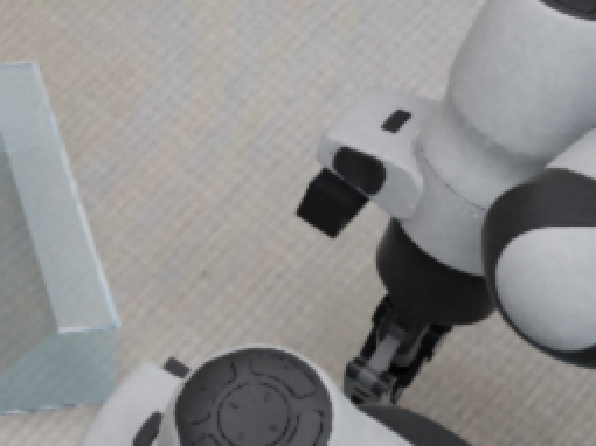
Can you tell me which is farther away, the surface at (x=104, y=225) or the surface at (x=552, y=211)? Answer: the surface at (x=104, y=225)
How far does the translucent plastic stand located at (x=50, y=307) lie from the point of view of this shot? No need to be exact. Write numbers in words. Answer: one hundred sixty-three centimetres
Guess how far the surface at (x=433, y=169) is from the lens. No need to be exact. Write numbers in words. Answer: one hundred forty-five centimetres
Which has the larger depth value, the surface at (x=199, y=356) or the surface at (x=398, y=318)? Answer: the surface at (x=199, y=356)
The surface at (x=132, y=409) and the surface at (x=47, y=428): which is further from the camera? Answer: the surface at (x=47, y=428)
